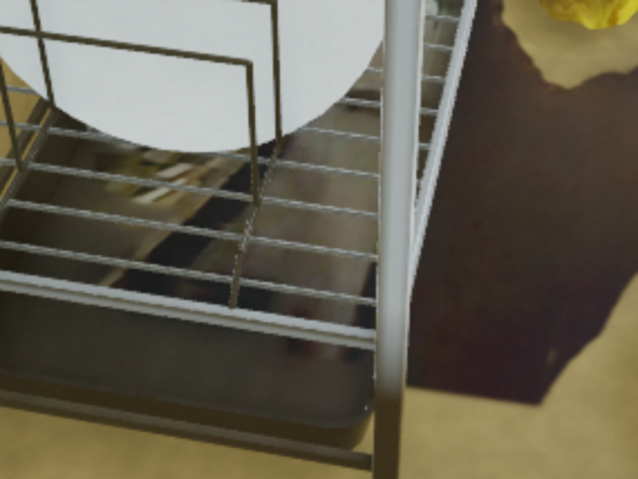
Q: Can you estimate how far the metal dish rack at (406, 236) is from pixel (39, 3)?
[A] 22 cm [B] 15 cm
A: A
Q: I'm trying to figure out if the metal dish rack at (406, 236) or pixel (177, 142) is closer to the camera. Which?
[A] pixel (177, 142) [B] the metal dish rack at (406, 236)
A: B
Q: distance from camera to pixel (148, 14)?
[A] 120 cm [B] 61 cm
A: B
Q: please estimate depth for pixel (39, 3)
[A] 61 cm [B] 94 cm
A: A
